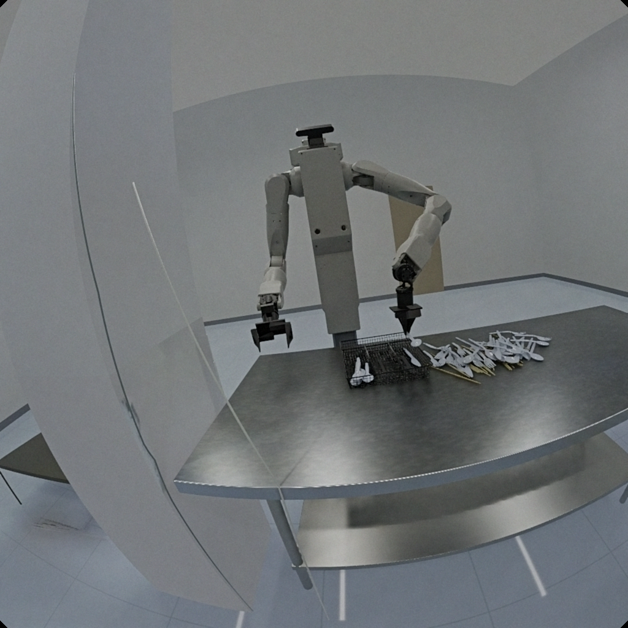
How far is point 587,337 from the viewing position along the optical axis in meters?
0.81

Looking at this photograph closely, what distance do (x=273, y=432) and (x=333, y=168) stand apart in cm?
110.1

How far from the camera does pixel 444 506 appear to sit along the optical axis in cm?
92.9

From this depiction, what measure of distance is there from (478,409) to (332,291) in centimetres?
92.4

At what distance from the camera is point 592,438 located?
3.094 ft

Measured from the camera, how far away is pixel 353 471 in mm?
531

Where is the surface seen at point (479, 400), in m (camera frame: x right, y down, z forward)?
(0.420, 0.220, 0.665)

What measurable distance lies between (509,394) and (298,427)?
555 mm

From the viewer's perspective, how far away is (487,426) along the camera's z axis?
563 mm

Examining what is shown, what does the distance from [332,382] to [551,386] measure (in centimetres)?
65.5

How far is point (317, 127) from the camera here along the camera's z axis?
117.8 cm

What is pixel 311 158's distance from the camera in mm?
1232

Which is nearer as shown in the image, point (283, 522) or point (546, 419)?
point (546, 419)

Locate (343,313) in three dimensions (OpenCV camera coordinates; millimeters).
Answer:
(144, -4, 1459)

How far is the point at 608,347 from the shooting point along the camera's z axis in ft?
2.28

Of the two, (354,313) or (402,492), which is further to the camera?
(354,313)

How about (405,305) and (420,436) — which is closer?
(420,436)

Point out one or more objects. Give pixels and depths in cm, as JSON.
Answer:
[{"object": "black wire cutlery basket", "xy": [393, 358], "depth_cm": 98.1}]
